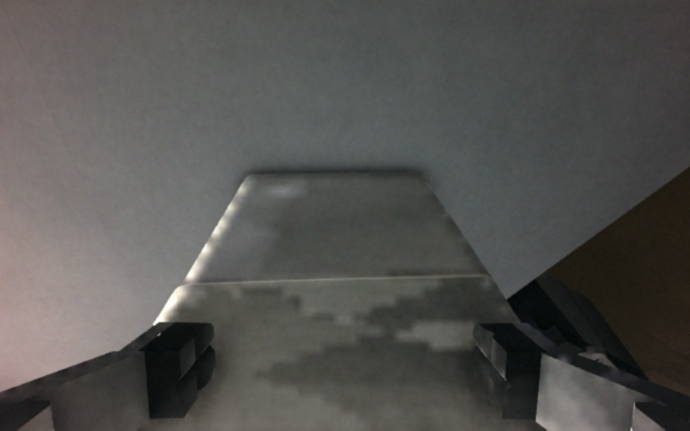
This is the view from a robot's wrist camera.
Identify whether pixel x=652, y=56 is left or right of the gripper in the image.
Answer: right
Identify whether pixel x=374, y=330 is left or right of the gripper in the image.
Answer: right
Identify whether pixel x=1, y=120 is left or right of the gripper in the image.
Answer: left
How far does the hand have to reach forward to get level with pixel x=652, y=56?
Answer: 4.5 in
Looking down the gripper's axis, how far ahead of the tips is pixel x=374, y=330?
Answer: 0.6 in
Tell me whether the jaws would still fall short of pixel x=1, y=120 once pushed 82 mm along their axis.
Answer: yes
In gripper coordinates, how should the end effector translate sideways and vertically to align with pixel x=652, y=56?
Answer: right: 8.1 in and up: 5.2 in
